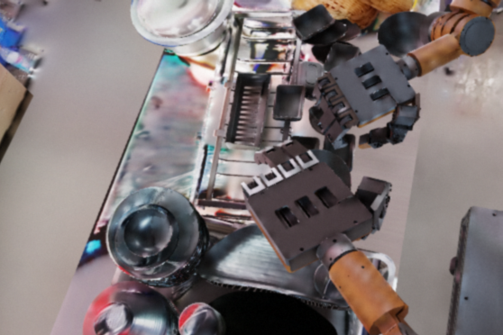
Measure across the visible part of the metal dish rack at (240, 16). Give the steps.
True size ≈ 17.3 cm
Edge pixels: (234, 44), (300, 48)
Size in the image = √((300 - 234)² + (48 - 44)²) = 66 px
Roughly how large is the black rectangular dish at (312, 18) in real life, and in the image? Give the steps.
True size ≈ 9.0 cm
Edge pixels: (296, 31), (329, 12)
Size in the image = √((329 - 296)² + (31 - 12)²) = 38 px
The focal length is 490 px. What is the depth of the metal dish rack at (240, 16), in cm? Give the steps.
Depth = focal length · true size / size in the image = 490 · 17.3 / 66 = 128.4 cm
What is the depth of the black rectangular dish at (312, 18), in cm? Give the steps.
Depth = focal length · true size / size in the image = 490 · 9.0 / 38 = 116.1 cm
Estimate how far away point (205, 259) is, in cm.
100.3
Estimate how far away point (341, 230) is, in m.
0.61
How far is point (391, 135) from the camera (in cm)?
96.0
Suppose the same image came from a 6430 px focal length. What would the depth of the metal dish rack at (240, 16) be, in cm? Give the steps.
Depth = focal length · true size / size in the image = 6430 · 17.3 / 66 = 1685.4 cm
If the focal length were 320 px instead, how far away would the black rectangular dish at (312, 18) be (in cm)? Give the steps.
Depth = focal length · true size / size in the image = 320 · 9.0 / 38 = 75.8 cm
